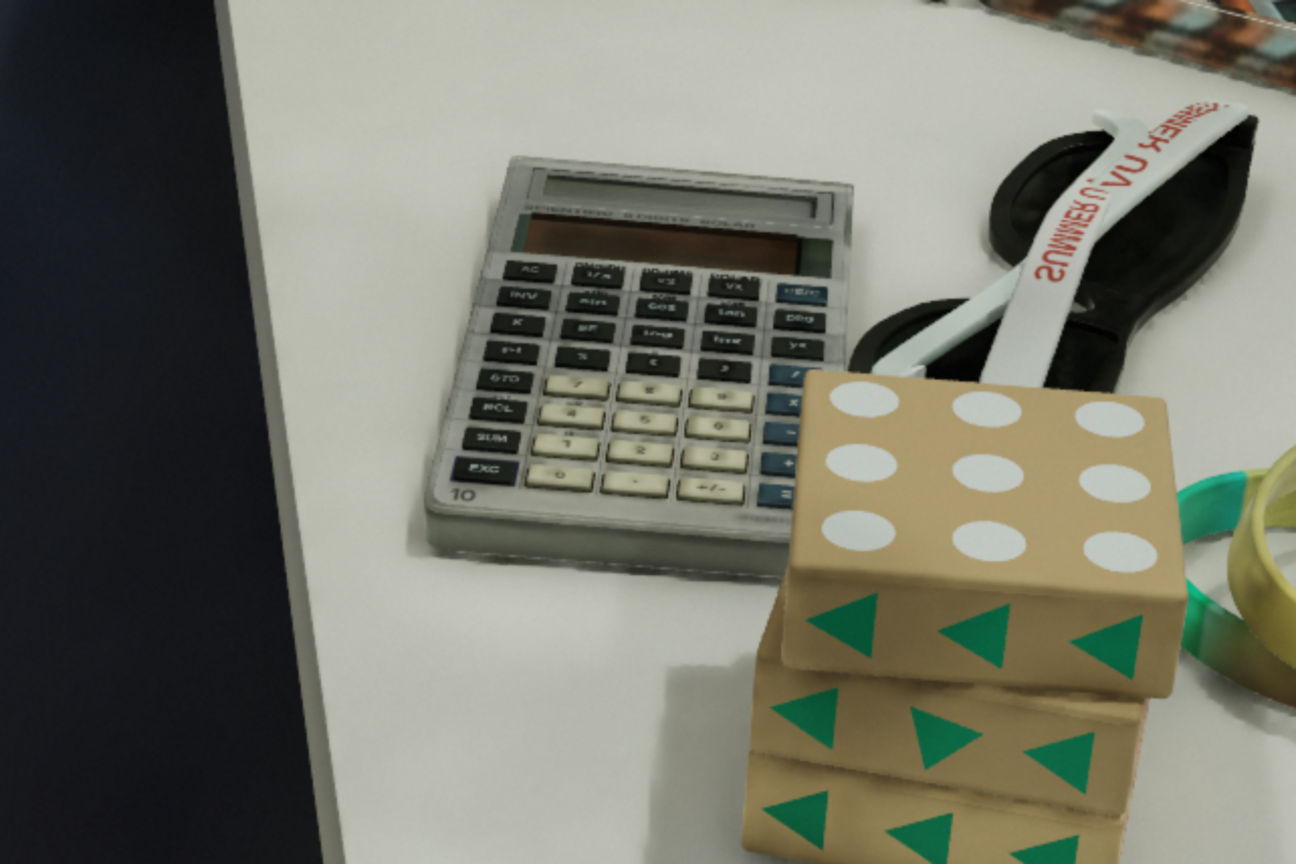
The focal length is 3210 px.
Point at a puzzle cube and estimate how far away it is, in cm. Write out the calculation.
Pixel: (941, 580)
Endpoints: (777, 595), (1176, 664)
Span in pixels = √((1176 - 777)² + (664 - 595)²) = 405 px
Physical span ≈ 5.7 cm
Depth = focal length · physical span / span in pixels = 3210 · 5.7 / 405 = 45.2 cm
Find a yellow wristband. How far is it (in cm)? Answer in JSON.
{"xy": [1248, 564], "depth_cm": 51.9}
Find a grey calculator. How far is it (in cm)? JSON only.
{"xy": [642, 317], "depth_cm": 60.0}
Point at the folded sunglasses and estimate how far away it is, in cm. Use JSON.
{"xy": [1068, 223], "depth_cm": 60.0}
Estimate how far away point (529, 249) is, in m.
0.620
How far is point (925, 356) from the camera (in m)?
0.588
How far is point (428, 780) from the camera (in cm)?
49.4
